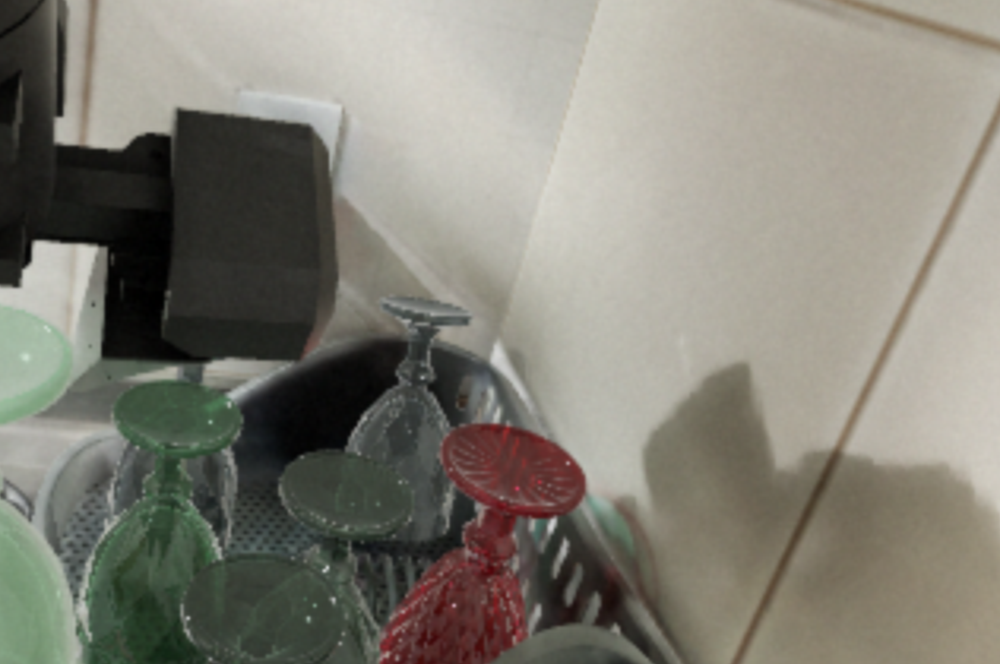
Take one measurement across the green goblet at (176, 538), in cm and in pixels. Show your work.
Physical size: about 5.8 cm
Opposite edges: (108, 529), (218, 544)
Size in pixels = sqrt((218 - 108)^2 + (544 - 529)^2) = 111 px
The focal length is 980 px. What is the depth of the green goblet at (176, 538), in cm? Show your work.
Depth = focal length * physical size / size in pixels = 980 * 5.8 / 111 = 51.2 cm
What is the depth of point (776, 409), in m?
0.419
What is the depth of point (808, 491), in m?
0.394
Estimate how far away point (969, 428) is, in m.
0.321
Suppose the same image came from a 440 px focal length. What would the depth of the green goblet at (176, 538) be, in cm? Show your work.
Depth = focal length * physical size / size in pixels = 440 * 5.8 / 111 = 23.0 cm
